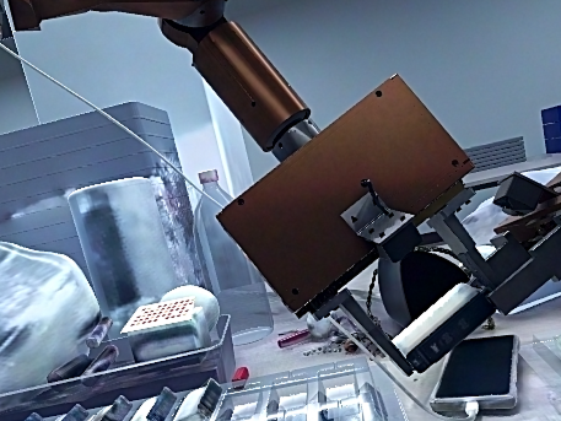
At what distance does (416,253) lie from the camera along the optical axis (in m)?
0.721

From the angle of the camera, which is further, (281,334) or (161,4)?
(281,334)

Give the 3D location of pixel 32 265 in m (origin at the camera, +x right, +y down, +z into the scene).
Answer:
(-0.337, 0.078, 0.739)

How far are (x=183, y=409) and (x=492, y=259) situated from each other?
0.310m

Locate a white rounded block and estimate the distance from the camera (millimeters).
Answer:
[436, 335], 343 millimeters

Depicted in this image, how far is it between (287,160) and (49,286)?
1.640 feet

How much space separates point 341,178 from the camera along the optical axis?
1.188 ft

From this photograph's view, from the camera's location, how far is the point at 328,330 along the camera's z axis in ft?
2.742

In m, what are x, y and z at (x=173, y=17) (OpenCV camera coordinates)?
(-0.070, -0.124, 0.376)

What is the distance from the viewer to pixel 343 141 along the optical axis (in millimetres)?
368

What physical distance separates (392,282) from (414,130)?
0.449 meters

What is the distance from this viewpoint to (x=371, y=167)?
0.364 meters

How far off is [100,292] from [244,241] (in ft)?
1.861

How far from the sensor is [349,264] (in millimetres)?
350

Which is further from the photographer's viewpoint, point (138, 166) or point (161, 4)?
point (138, 166)

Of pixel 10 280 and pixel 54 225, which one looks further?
pixel 54 225

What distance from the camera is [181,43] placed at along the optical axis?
0.407 metres

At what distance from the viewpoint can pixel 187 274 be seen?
1.053m
